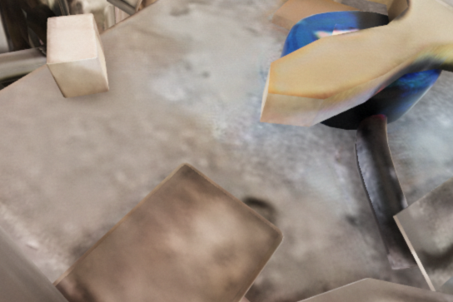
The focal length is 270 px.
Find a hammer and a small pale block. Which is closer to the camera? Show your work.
Hammer: at (206, 243), depth ≈ 7.8 cm
Small pale block: at (76, 72), depth ≈ 13.6 cm
Depths: 7.8 < 13.6
Answer: hammer
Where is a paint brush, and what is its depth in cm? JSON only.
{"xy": [424, 17], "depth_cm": 12.2}
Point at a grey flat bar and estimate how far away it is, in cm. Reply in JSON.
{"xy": [443, 236], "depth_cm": 9.9}
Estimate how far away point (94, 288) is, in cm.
7.1
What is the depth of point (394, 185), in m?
0.107
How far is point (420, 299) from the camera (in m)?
0.089
